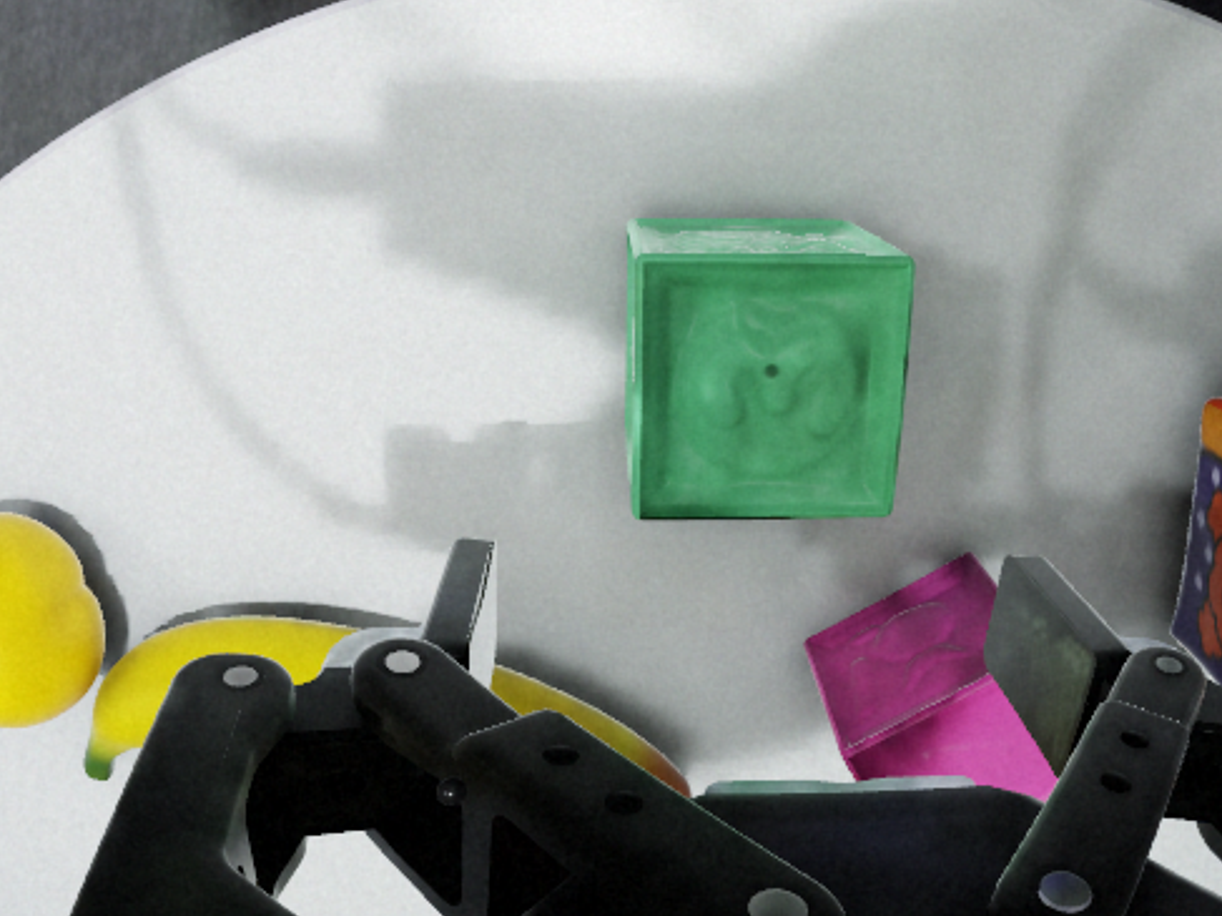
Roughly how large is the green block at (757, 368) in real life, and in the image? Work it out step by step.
Physical span ~ 5.8 cm
Edge pixels: (624, 368), (907, 368)
Span in pixels = 907 - 624 = 283 px
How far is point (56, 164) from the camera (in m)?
0.23
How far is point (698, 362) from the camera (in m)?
0.19
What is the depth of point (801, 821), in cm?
9.0
